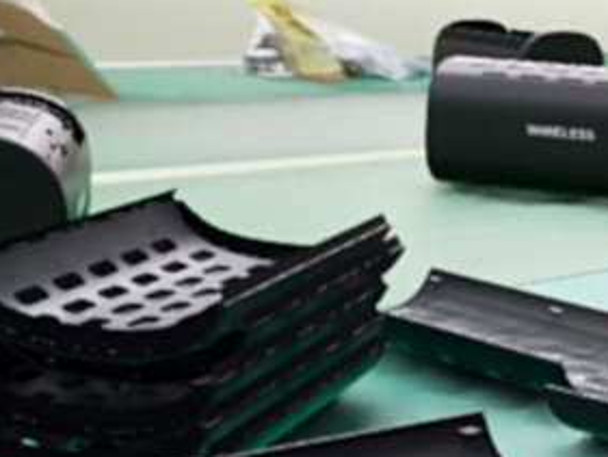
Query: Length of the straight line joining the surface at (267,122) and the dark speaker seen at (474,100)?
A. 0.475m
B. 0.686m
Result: A.
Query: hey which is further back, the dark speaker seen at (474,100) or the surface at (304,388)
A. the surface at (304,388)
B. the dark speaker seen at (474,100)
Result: B.
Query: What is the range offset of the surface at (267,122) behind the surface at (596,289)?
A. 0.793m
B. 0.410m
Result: A.
